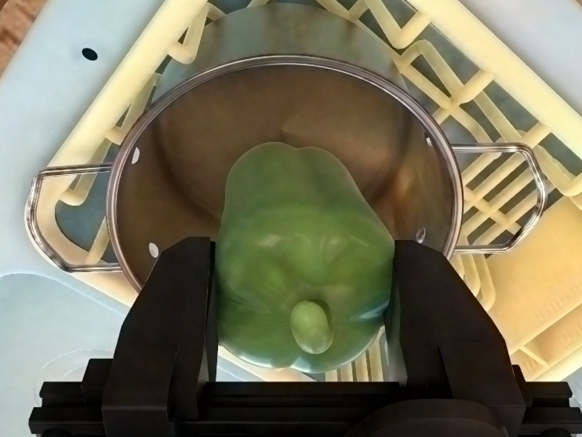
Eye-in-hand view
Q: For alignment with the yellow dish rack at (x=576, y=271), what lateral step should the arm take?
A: Right by 9.5 cm.
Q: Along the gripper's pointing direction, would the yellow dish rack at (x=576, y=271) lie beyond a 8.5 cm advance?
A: Nope.
